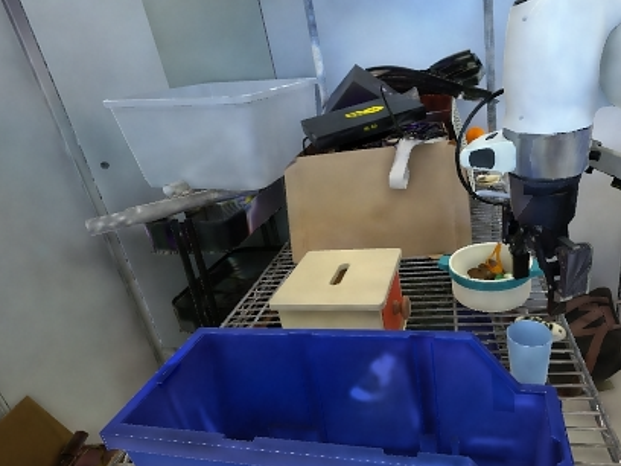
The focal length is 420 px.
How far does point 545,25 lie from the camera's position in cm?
33.4

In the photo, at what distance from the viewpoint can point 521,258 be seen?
51.6cm

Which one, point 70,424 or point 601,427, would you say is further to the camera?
point 70,424

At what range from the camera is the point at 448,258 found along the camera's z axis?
2.149 feet

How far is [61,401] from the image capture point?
1182 mm

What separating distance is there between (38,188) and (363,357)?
1071 mm

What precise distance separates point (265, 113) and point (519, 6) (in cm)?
83.0

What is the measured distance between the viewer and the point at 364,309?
492 mm

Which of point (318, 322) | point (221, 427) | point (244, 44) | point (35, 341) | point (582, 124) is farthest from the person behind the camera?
point (244, 44)

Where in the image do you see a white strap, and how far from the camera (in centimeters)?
[399,178], 76.9 centimeters

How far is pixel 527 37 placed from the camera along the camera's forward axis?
34.7cm

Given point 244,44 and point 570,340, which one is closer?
point 570,340

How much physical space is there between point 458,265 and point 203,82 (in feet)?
3.921

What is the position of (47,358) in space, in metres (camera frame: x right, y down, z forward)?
(-0.631, 0.310, 1.157)

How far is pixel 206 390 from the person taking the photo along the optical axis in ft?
1.508

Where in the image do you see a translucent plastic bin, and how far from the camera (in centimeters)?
[181,122], 112.5 centimeters

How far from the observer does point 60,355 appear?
118.7 centimetres

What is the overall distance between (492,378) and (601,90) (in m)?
0.296

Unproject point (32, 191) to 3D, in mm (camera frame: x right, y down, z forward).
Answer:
(-665, -104, 1152)
